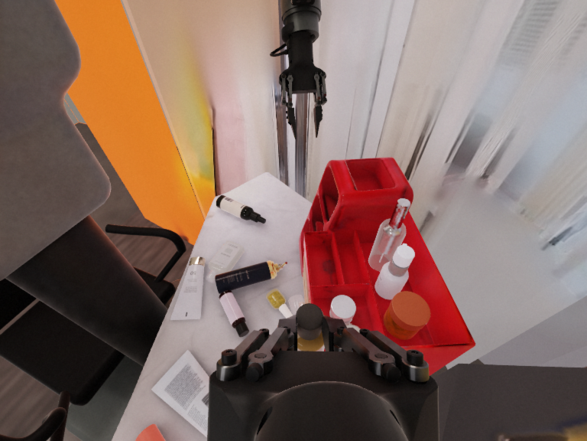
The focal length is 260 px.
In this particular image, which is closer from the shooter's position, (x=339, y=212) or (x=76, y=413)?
(x=339, y=212)

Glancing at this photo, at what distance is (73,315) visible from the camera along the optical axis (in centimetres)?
44.0

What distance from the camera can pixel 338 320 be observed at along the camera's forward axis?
184 millimetres

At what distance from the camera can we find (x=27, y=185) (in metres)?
0.29

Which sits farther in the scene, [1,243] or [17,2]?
[1,243]

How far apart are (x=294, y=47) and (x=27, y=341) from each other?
3.704ft

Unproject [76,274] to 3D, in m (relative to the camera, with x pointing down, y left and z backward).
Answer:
(0.081, 0.326, -0.389)

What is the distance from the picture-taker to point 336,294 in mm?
406

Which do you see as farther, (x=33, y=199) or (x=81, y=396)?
(x=81, y=396)

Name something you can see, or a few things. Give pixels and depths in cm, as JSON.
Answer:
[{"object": "small white bottle", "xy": [393, 284], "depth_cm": 37.5}, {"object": "pink-labeled brown bottle", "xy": [225, 298], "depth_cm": 54.1}, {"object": "large white tube", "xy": [192, 392], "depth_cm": 42.9}]

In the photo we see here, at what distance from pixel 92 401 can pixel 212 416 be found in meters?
1.09

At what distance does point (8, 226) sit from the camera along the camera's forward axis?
0.28 metres

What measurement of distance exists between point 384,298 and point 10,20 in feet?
1.74

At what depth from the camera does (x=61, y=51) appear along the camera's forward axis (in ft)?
0.89

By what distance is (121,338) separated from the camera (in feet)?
1.73

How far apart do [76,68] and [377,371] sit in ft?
1.35

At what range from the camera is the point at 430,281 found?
364mm

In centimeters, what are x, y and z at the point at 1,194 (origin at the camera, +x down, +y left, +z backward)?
(-2.7, 30.8, -27.3)
